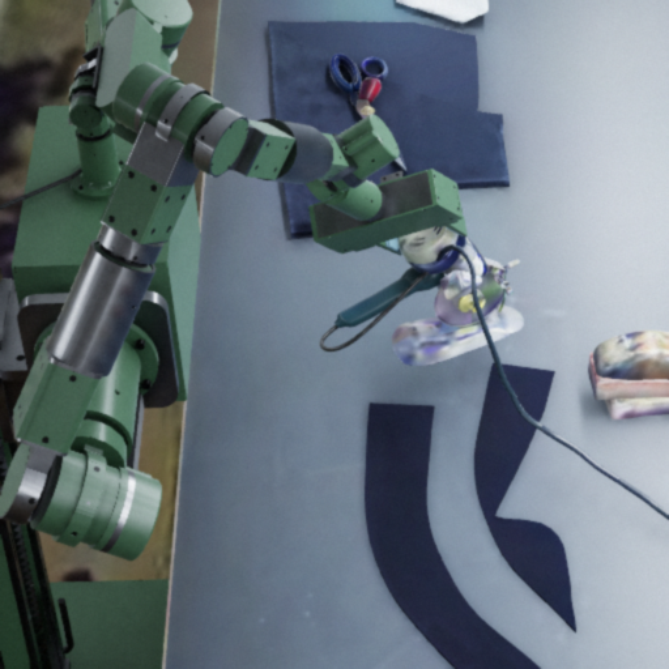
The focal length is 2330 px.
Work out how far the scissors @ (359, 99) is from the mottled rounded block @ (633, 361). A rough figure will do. It comes to 69 centimeters.
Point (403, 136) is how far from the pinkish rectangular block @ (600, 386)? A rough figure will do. Roughly 60 centimeters.
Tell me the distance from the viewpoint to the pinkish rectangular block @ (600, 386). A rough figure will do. Roughly 278 centimeters from the viewpoint.
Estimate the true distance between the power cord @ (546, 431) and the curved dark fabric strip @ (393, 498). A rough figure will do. Estimated: 20 centimeters.
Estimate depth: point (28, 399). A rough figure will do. The camera is 222 centimeters from point (28, 399).
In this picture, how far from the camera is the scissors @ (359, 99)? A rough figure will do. Its depth is about 327 centimeters.
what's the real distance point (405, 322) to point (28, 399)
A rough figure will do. My estimate is 84 centimeters.
